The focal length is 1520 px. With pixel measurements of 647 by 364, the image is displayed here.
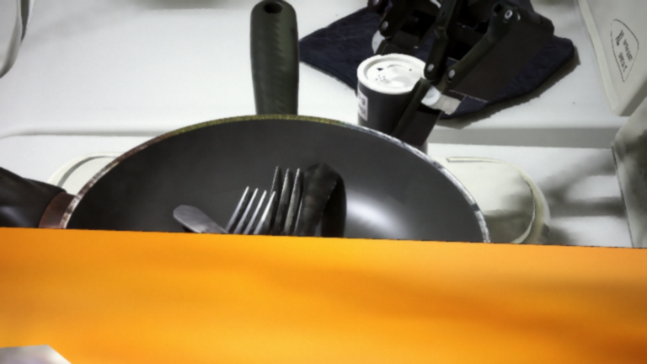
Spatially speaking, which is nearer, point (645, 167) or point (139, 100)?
point (645, 167)

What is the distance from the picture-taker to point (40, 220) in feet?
2.400

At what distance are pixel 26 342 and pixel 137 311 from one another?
0.033 metres

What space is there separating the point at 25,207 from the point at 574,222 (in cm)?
38.0

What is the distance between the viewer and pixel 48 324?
0.435 m

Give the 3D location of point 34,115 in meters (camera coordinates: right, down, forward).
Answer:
(-0.202, -0.047, 1.062)

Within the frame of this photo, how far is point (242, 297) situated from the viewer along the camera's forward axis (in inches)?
17.43

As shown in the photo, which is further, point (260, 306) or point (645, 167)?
point (645, 167)

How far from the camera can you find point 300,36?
1.148 meters

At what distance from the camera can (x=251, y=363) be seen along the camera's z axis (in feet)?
1.400

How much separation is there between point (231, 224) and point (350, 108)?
0.992 feet

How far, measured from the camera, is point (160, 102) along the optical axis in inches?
42.34

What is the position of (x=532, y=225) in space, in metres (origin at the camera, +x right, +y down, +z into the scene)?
(0.132, 0.027, 0.960)

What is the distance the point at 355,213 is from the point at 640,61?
1.133 feet

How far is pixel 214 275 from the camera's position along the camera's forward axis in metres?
0.448

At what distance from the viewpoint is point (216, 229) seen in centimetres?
76.4
